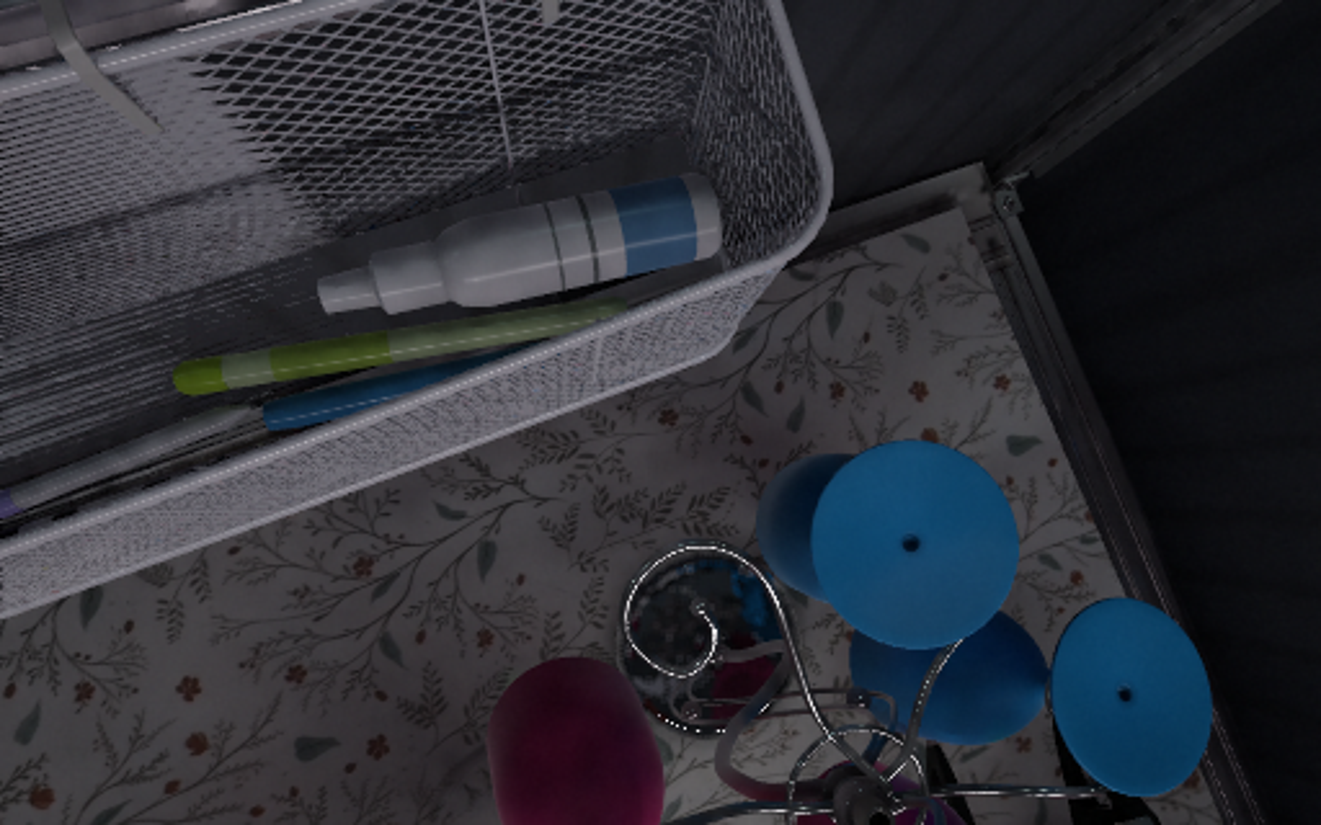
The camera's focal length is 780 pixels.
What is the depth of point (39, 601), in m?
0.24
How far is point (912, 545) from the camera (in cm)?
29.0
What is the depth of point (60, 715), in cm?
55.3
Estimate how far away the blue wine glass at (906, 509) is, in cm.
28.6
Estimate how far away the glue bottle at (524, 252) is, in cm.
24.1
